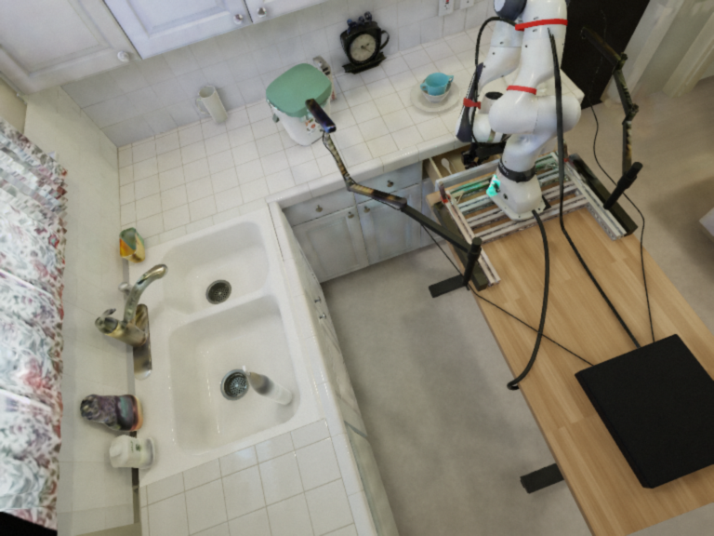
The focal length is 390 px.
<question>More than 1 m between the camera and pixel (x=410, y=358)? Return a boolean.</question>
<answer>True</answer>
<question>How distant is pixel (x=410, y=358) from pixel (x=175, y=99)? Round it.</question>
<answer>1.7 m</answer>
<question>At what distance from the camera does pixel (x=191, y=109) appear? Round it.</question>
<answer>1.8 m</answer>
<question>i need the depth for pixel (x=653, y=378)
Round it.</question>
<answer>1.1 m</answer>
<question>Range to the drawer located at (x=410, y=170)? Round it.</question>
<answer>1.7 m</answer>
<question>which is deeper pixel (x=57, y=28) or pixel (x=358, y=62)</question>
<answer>Pixel (x=358, y=62)</answer>
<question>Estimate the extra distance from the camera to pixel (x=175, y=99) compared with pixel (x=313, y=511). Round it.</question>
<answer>0.7 m</answer>
